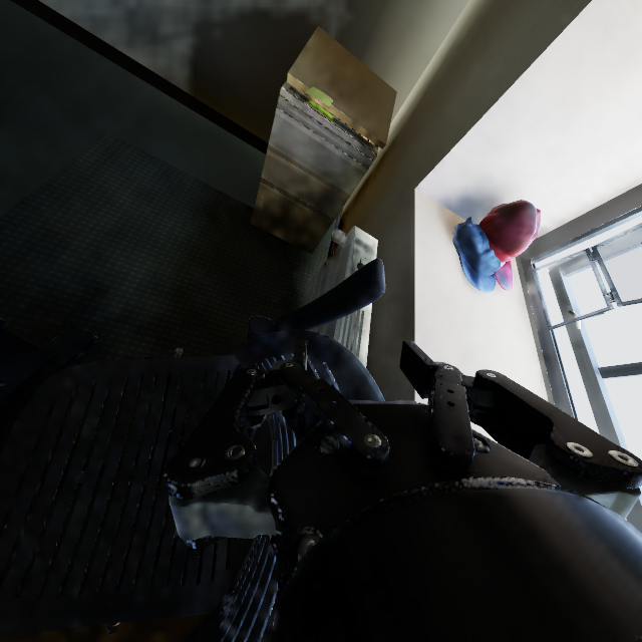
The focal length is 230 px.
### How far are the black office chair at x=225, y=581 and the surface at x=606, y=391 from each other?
110.4 centimetres

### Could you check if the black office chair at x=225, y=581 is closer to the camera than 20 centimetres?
No

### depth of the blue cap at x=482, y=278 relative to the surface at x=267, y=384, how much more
57.9 centimetres

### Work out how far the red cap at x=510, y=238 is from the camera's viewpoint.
63.9 centimetres

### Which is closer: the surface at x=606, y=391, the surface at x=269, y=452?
The surface at x=269, y=452

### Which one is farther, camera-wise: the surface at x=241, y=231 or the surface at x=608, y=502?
The surface at x=241, y=231

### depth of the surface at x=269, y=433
60.0 centimetres

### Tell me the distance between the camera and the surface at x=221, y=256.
119.3 centimetres

